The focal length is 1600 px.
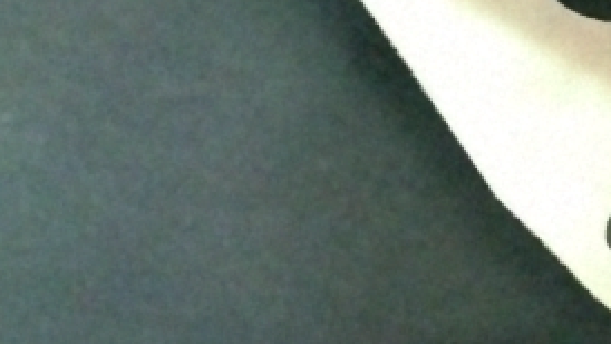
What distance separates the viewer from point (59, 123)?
0.248 meters

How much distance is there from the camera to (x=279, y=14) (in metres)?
0.244

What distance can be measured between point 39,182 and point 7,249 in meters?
0.013

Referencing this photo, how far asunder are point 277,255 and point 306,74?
0.099 feet

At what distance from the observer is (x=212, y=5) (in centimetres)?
24.3

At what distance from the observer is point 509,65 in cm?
21.2

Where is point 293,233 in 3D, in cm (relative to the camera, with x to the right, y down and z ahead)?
(-0.2, 1.0, 25.5)

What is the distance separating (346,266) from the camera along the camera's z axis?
0.257 meters

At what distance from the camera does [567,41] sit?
0.211 m

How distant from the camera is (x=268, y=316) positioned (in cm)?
25.9

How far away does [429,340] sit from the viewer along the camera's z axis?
0.262m

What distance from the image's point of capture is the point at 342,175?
0.827 ft

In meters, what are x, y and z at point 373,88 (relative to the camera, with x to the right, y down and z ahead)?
(0.011, -0.013, 0.248)

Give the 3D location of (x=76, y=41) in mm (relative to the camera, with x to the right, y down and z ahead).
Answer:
(-35, -20, 244)
